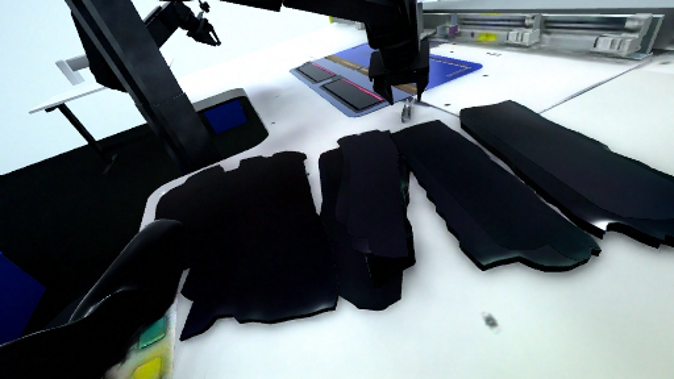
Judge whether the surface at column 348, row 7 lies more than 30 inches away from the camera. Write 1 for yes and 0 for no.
0

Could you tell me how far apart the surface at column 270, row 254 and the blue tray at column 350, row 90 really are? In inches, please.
approximately 21.5 inches

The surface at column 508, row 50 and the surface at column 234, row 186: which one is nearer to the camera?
the surface at column 234, row 186

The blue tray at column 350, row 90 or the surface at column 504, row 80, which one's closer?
the surface at column 504, row 80

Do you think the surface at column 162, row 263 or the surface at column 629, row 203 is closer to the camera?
the surface at column 629, row 203

